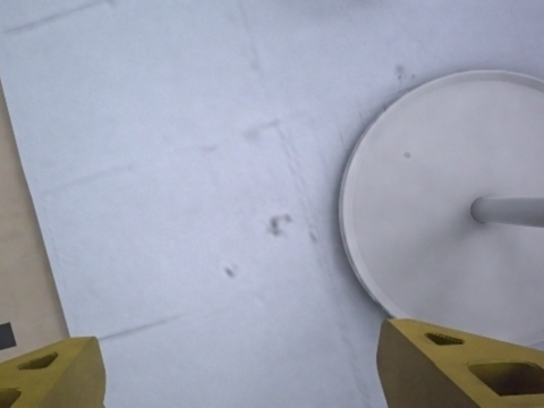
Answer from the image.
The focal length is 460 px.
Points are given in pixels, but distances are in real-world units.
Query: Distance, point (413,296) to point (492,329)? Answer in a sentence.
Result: Measured point to point, point (413,296) and point (492,329) are 6.2 cm apart.
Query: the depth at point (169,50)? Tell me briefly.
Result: The camera is separated from point (169,50) by 35.4 cm.
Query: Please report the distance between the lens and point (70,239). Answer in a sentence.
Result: In this image, the depth of point (70,239) is roughly 35.2 cm.
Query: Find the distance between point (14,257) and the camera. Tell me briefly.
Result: Point (14,257) is at a depth of 36.7 cm.
